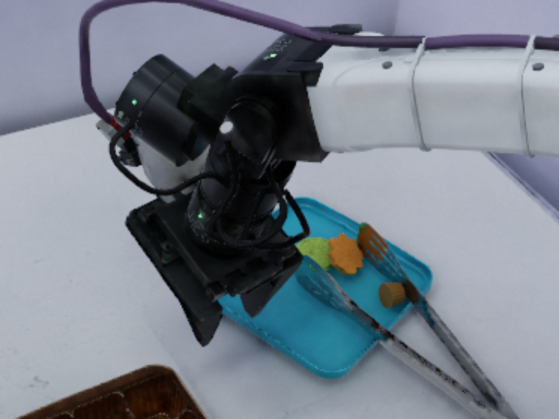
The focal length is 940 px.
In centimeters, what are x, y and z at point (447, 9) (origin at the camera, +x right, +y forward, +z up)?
(21.4, 121.2, 25.5)

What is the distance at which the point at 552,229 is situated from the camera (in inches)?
41.08

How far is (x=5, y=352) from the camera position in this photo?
861 mm

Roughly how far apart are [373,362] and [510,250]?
0.231m

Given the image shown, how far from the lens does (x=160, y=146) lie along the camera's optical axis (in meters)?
0.634

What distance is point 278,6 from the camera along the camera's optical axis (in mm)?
1195

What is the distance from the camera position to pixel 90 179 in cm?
104.7

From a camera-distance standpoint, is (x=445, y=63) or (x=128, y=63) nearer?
(x=445, y=63)

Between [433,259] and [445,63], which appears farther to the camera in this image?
[433,259]

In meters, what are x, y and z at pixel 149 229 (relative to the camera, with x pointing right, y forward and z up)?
(-0.097, 0.713, -0.015)

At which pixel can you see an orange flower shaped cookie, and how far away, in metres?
(350,253), 0.960 metres

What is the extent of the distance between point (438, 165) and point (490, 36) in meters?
0.618

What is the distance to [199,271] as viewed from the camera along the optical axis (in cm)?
68.7

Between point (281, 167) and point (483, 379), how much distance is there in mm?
348

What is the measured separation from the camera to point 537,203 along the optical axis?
43.13 inches

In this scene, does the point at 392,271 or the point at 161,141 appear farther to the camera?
the point at 392,271

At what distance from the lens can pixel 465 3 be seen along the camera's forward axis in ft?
3.865

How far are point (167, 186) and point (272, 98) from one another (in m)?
0.183
